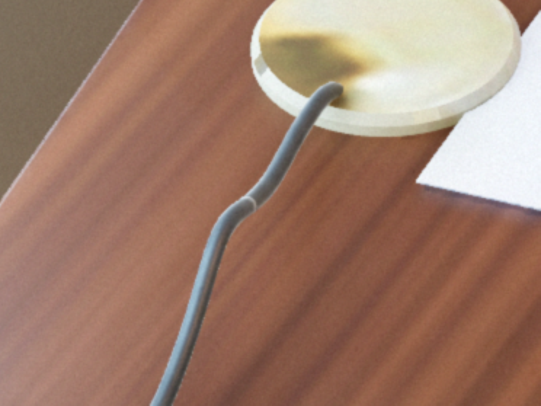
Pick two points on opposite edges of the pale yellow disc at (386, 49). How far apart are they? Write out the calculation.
Real size ≈ 6.5 cm
Endpoints: (251, 49), (522, 49)
Size in pixels = 522 − 251 = 271 px
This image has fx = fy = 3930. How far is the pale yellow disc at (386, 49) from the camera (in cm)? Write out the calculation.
Distance from the camera = focal length × real size / size in pixels = 3930 × 6.5 / 271 = 94.3 cm
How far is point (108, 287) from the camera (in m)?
0.902
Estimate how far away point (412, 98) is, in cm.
94.1
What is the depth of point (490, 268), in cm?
89.8
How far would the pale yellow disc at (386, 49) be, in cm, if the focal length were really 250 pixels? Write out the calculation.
Distance from the camera = focal length × real size / size in pixels = 250 × 6.5 / 271 = 6.0 cm
